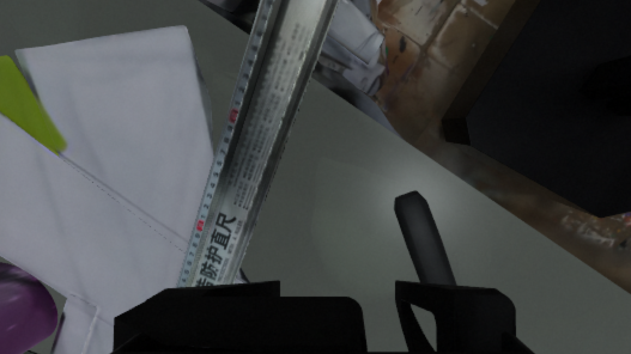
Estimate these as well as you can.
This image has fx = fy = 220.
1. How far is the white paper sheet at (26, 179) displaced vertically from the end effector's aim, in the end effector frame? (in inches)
2.9 up
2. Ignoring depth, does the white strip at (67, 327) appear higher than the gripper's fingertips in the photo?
no
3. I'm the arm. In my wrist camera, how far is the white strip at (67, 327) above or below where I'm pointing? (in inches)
3.1 down
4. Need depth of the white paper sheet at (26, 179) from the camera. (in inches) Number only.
7.7
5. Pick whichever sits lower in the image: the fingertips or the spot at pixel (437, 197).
the fingertips
